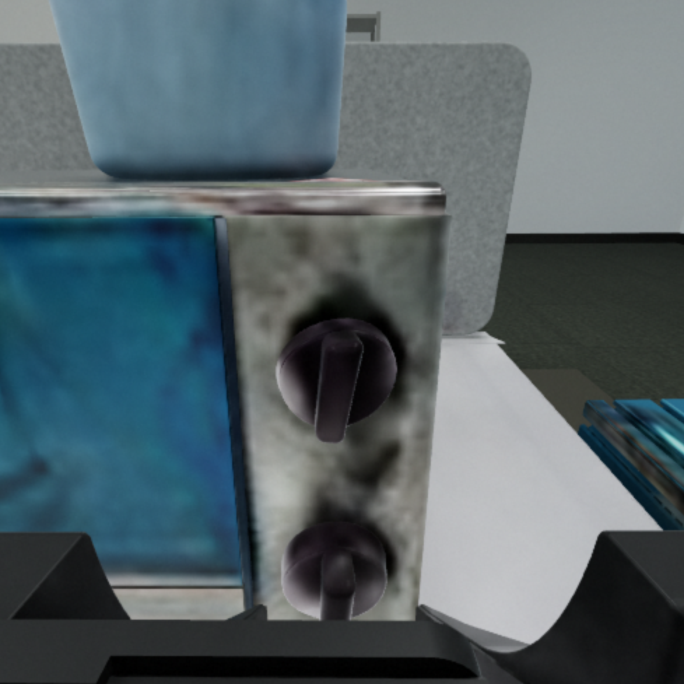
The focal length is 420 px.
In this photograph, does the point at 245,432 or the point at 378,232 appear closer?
the point at 378,232

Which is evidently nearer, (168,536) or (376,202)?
(376,202)

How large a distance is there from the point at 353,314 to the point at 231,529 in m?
0.092

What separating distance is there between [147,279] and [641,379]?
1964 mm

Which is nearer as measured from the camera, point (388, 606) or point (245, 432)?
point (245, 432)

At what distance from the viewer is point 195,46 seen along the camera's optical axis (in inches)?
4.87

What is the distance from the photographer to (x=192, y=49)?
0.124 metres

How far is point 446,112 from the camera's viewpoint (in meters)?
0.441

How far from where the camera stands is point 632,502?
0.289m

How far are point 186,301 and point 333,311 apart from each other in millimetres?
45

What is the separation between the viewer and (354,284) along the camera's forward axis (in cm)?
12.7

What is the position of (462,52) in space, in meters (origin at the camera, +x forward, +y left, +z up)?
(0.419, -0.121, 0.292)

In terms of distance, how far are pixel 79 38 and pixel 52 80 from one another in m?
0.391

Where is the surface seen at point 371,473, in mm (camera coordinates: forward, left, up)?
(150, -10, -46)

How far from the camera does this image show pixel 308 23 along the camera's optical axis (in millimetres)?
137

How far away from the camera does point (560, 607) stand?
8.76 inches

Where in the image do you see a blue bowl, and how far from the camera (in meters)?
(151, 35), 0.122 meters

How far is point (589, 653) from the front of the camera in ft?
0.166
